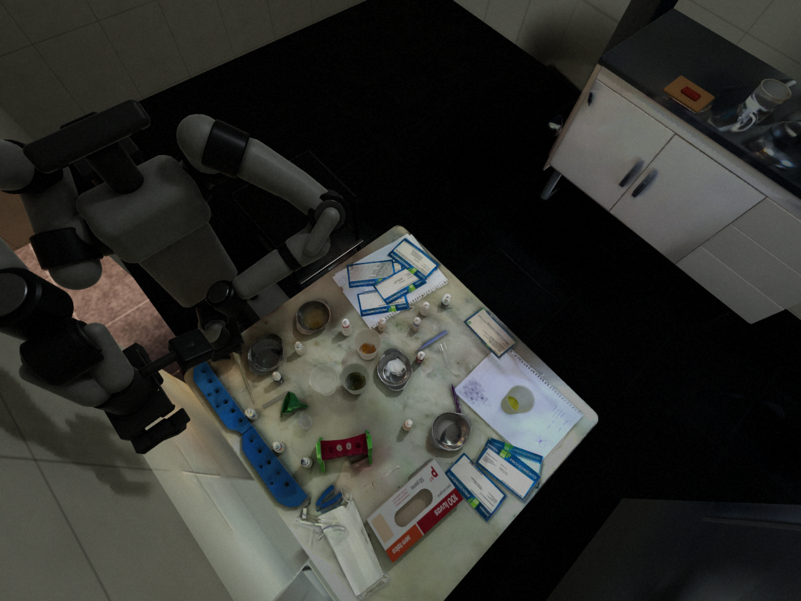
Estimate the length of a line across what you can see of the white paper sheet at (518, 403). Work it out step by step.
True size ≈ 27.4 cm
Edges: (478, 366), (559, 440)
Apparent size = √((559 - 478)² + (440 - 366)²) = 110 px
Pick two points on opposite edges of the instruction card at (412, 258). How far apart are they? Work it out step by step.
True size ≈ 13.9 cm
Edges: (396, 246), (431, 273)
Apparent size = √((431 - 396)² + (273 - 246)²) = 44 px
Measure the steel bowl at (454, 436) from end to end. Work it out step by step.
True size ≈ 9.3 cm
Edges: (446, 450), (454, 412)
Apparent size = √((454 - 446)² + (450 - 412)²) = 39 px
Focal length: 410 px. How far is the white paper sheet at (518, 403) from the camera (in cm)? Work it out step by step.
Depth = focal length × true size / apparent size = 410 × 27.4 / 110 = 102.1 cm
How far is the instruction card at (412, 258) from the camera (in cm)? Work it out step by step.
Depth = focal length × true size / apparent size = 410 × 13.9 / 44 = 129.5 cm
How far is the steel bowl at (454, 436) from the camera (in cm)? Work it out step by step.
Depth = focal length × true size / apparent size = 410 × 9.3 / 39 = 97.8 cm
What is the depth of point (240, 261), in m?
2.08
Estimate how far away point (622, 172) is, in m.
1.85
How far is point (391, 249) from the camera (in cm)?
124.2
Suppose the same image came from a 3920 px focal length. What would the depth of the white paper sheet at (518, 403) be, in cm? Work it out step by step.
Depth = focal length × true size / apparent size = 3920 × 27.4 / 110 = 976.4 cm
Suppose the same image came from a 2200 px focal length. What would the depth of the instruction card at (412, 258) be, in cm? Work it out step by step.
Depth = focal length × true size / apparent size = 2200 × 13.9 / 44 = 695.0 cm
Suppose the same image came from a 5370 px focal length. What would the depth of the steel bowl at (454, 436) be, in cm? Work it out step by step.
Depth = focal length × true size / apparent size = 5370 × 9.3 / 39 = 1280.5 cm
